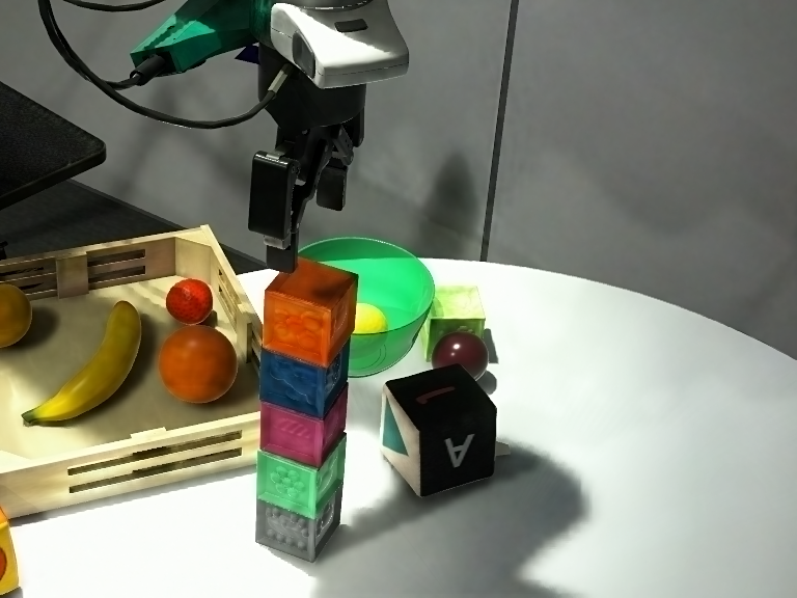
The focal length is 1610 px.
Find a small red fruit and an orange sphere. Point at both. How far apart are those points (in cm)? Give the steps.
Small red fruit: pixel (191, 297), depth ~ 155.2 cm
Orange sphere: pixel (188, 356), depth ~ 144.1 cm
Offset across the image ~ 5.4 cm
Depth offset = 155.2 - 144.1 = 11.1 cm
Total distance = sqrt(offset across the image**2 + depth offset**2) = sqrt(5.4**2 + 11.1**2) = 12.3 cm
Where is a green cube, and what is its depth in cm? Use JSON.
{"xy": [300, 497], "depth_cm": 130.3}
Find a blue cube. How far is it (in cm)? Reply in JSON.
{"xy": [304, 385], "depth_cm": 123.1}
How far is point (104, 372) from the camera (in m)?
1.458
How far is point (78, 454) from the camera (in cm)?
134.7
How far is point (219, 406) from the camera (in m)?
1.484
